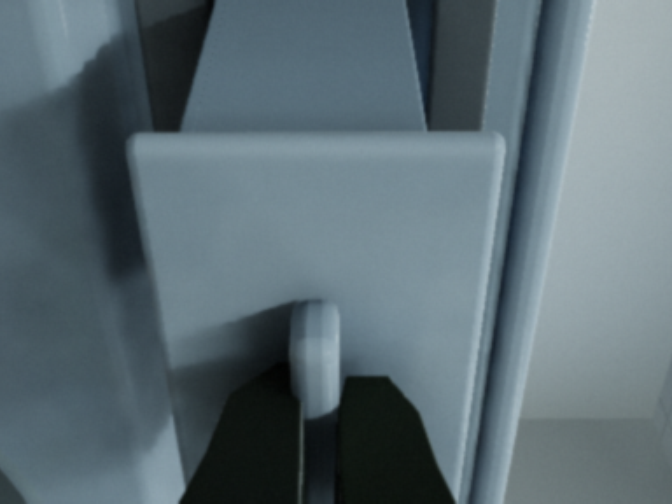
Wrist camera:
* **measured distance the spot at <130, 315> to the spot at <69, 79> (cm):** 6
* **the spot at <284, 403> vs the spot at <363, 18> closest:** spot at <284, 403>
* **the spot at <109, 77> range from camera (cm):** 17
* **the spot at <228, 7> ↔ the spot at <284, 403> distance (cm):** 8
* **shallower of the spot at <69, 79> and the spot at <130, 315>:** spot at <69, 79>
* **the spot at <471, 291> distance to camera (cm):** 13
* **the spot at <363, 18> to the spot at <109, 77> dist (cm):** 5
* **depth of the spot at <228, 7> (cm):** 16
